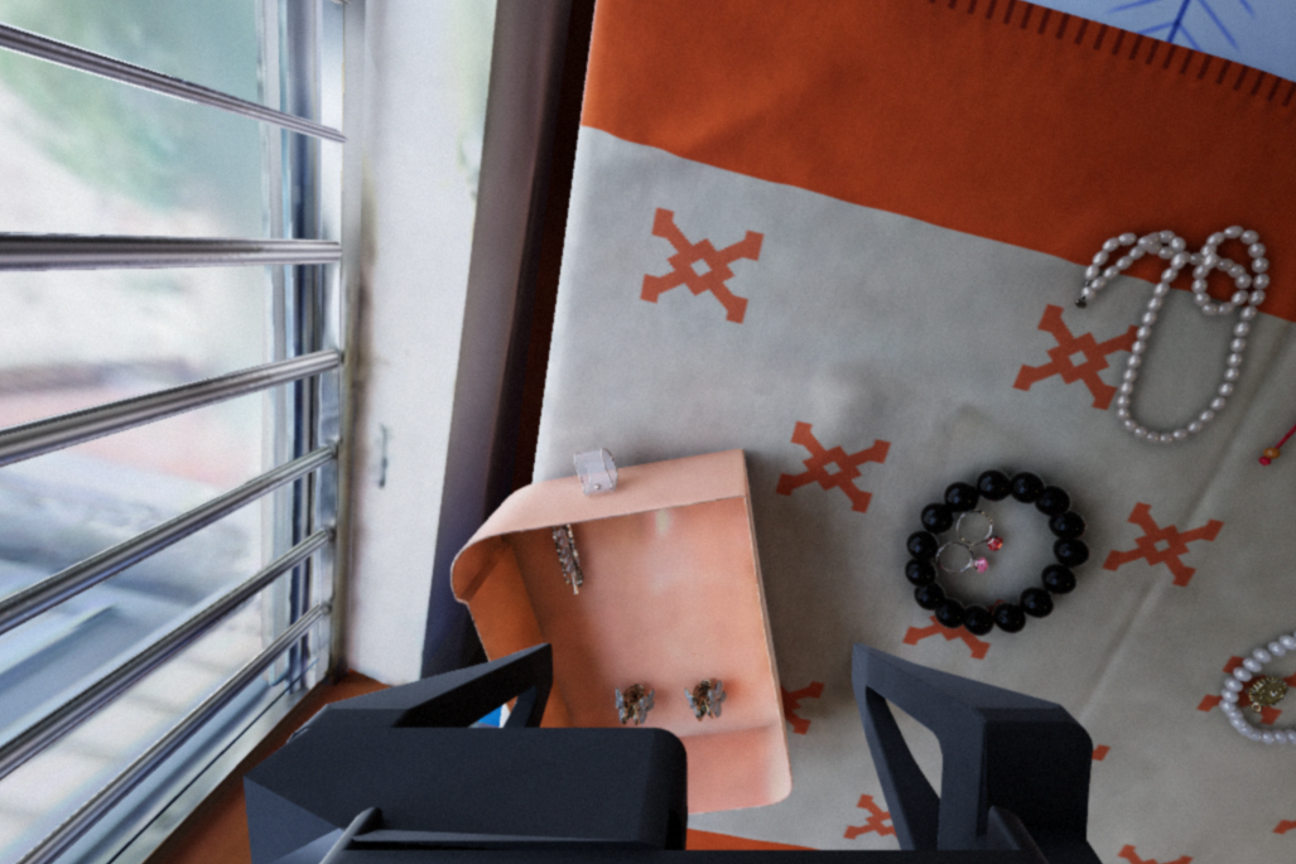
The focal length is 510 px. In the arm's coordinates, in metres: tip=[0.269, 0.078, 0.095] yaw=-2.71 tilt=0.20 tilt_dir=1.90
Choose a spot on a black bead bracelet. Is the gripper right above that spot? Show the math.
Black bead bracelet: pixel (1055, 498)
Going straight down, the gripper lands at: (710, 516)
Gap right in the picture ≈ 0.163 m
Gap up in the picture ≈ 0.017 m
Picture right, in the arm's axes = (cos(yaw), sin(yaw)) = (cos(-2.71), sin(-2.71)) = (-0.908, -0.418)
Picture up, in the arm's axes = (-sin(yaw), cos(yaw)) = (0.418, -0.908)
Move = gap right × picture right + gap up × picture up = 0.163 × (-0.908, -0.418) + 0.017 × (0.418, -0.908) = (-0.141, -0.084) m
Target = tip + move = (0.269, 0.078) + (-0.141, -0.084) = (0.128, -0.006) m
Length of the move = √((-0.141)² + (-0.084)²) = 0.164 m
Lined up (within 0.02 m)? 0.164 ≥ 0.02, so no
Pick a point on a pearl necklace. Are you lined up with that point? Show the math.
Pearl necklace: pixel (1174, 252)
Going straight down, the gripper lands at: (710, 516)
Gap right in the picture ≈ 0.196 m
Gap up in the picture ≈ 0.128 m
Picture right, in the arm's axes = (cos(yaw), sin(yaw)) = (cos(-2.71), sin(-2.71)) = (-0.908, -0.418)
Picture up, in the arm's axes = (-sin(yaw), cos(yaw)) = (0.418, -0.908)
Move = gap right × picture right + gap up × picture up = 0.196 × (-0.908, -0.418) + 0.128 × (0.418, -0.908) = (-0.124, -0.198) m
Target = tip + move = (0.269, 0.078) + (-0.124, -0.198) = (0.145, -0.120) m
Length of the move = √((-0.124)² + (-0.198)²) = 0.234 m
Lined up (within 0.02 m)? 0.234 ≥ 0.02, so no
